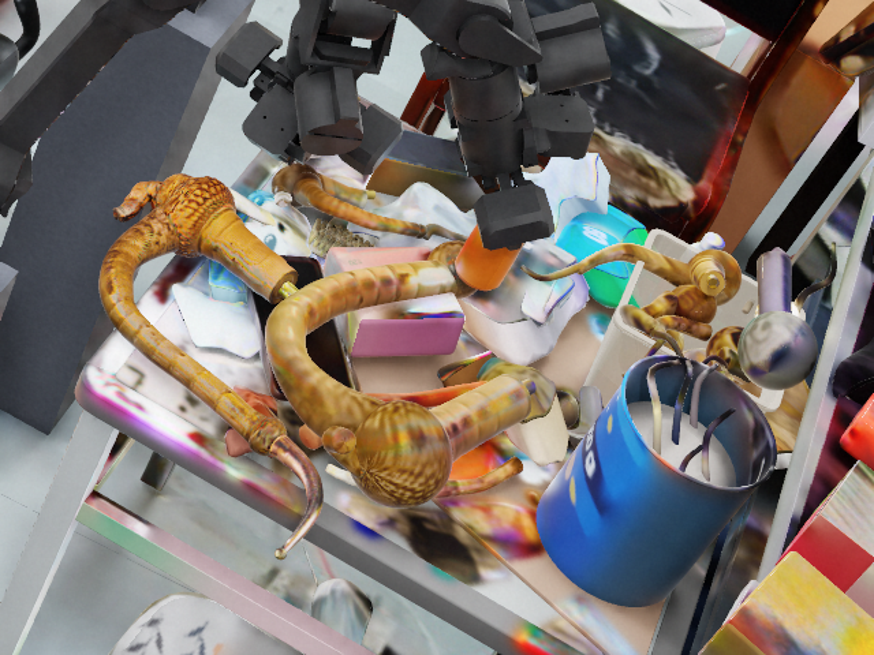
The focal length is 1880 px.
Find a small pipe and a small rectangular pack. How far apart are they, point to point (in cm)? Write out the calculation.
Small pipe: at (708, 273), depth ~ 180.5 cm
Small rectangular pack: at (410, 335), depth ~ 172.9 cm
Offset across the image ~ 29.1 cm
Depth offset = 180.5 - 172.9 = 7.6 cm
Total distance = sqrt(offset across the image**2 + depth offset**2) = sqrt(29.1**2 + 7.6**2) = 30.1 cm
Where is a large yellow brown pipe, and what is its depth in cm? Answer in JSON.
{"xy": [385, 467], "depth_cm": 155.6}
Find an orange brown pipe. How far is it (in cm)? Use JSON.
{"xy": [194, 219], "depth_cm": 169.7}
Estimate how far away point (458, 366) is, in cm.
173.4
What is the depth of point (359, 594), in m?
2.333
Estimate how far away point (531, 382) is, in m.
1.704
